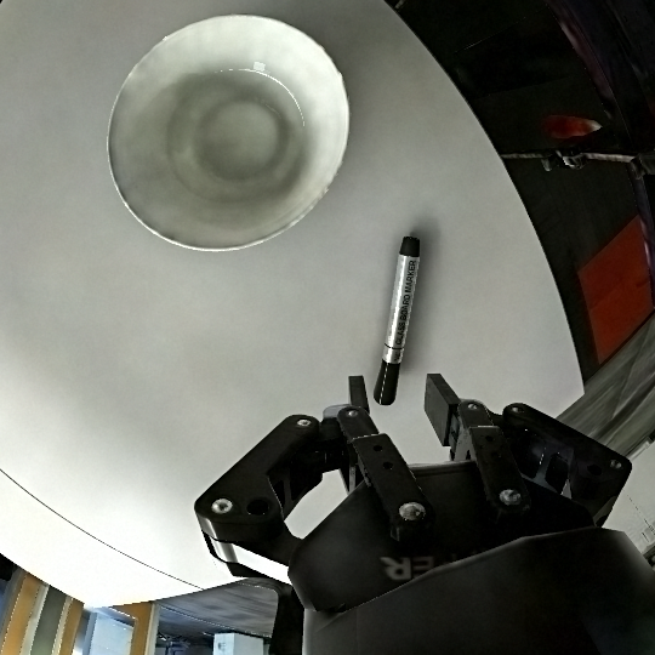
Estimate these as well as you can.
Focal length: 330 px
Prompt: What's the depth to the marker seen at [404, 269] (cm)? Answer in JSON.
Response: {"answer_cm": 22.7}

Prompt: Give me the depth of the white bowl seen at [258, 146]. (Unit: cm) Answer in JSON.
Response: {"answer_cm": 18.3}

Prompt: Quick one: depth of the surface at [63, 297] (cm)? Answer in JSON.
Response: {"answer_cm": 22.4}

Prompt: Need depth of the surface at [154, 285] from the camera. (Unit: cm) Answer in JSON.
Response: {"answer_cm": 23.0}

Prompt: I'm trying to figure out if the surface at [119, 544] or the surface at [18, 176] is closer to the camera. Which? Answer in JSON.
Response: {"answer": "surface at [18, 176]"}

